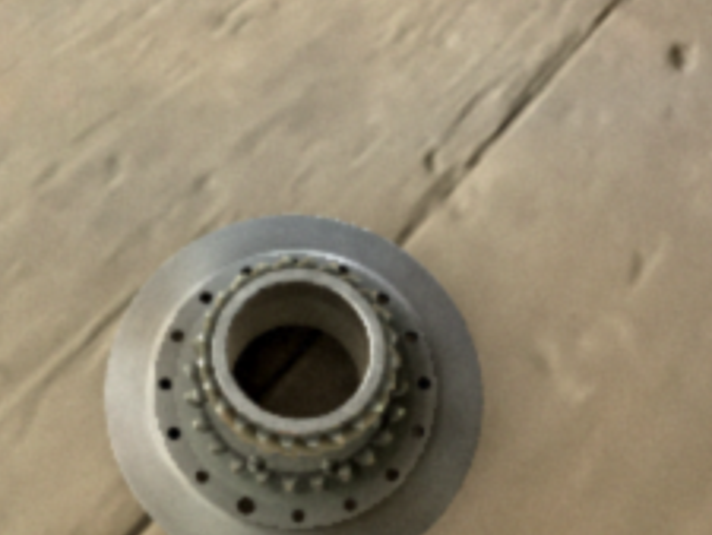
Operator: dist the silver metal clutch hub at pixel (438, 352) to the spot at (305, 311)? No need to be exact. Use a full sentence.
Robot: The direct distance between the silver metal clutch hub at pixel (438, 352) and the spot at (305, 311) works out to 4cm.
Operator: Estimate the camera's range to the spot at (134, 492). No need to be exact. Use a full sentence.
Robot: The camera is separated from the spot at (134, 492) by 19cm.
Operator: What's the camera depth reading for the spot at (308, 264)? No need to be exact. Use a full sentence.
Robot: The z-distance from the camera to the spot at (308, 264) is 18cm.
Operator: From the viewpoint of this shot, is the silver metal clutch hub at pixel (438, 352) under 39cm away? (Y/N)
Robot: Y
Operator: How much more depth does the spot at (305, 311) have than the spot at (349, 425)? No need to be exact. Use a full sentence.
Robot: The distance from the camera to the spot at (305, 311) exceeds that to the spot at (349, 425) by 3cm.
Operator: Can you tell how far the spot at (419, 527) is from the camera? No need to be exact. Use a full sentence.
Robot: Seen from the camera, the spot at (419, 527) lies at a depth of 19cm.
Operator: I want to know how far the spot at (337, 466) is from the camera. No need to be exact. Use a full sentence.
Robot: In this image, the depth of the spot at (337, 466) is roughly 18cm.
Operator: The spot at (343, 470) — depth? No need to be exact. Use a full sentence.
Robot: From the viewpoint of this photo, the spot at (343, 470) is 19cm away.
